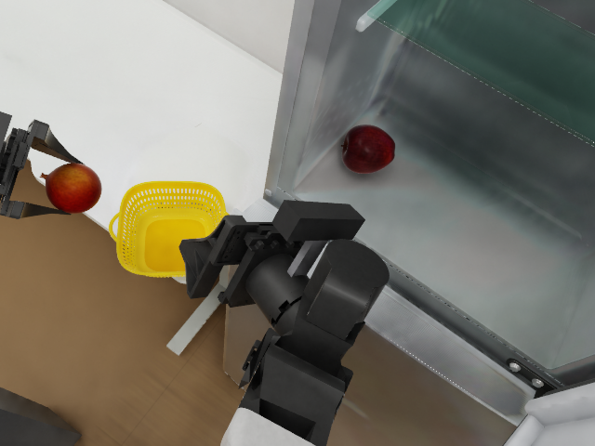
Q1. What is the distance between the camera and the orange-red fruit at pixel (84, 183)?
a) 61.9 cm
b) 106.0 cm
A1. a

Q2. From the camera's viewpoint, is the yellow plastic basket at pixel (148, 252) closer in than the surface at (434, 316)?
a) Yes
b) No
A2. b

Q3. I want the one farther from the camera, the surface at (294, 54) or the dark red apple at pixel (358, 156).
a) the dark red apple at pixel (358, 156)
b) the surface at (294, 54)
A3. a

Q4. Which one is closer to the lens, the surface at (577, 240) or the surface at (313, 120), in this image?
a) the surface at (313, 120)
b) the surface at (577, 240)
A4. a

